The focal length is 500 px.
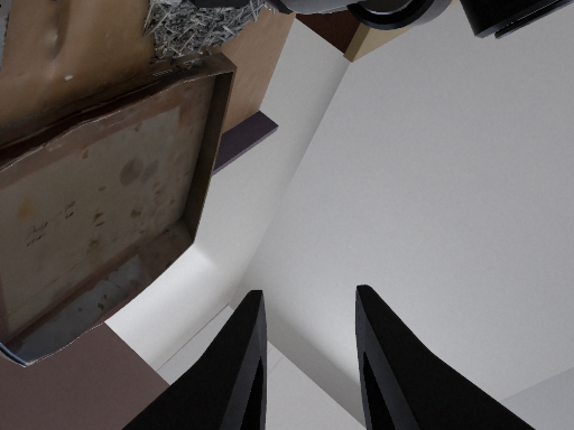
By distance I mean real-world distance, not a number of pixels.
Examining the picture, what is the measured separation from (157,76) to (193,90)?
0.088 meters

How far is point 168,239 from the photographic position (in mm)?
775

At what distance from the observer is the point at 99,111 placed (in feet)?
1.665

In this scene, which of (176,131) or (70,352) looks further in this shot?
(70,352)

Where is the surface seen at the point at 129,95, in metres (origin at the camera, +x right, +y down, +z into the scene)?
(-0.169, -0.128, 0.538)

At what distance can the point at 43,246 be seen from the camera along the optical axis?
0.577 m

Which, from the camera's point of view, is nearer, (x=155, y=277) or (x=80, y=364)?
(x=155, y=277)

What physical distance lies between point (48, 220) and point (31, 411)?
131.1cm

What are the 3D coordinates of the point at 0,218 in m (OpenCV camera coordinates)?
(-0.290, 0.004, 0.507)

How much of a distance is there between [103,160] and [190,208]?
21.0 centimetres

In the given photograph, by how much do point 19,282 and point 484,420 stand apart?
0.612m

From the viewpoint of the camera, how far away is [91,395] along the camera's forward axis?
1.725 metres

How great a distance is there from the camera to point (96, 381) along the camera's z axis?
1.776 metres

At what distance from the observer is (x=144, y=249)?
751mm

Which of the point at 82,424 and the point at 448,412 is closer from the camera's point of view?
the point at 448,412

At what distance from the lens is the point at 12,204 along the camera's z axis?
0.511m

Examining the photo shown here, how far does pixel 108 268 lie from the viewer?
0.704m
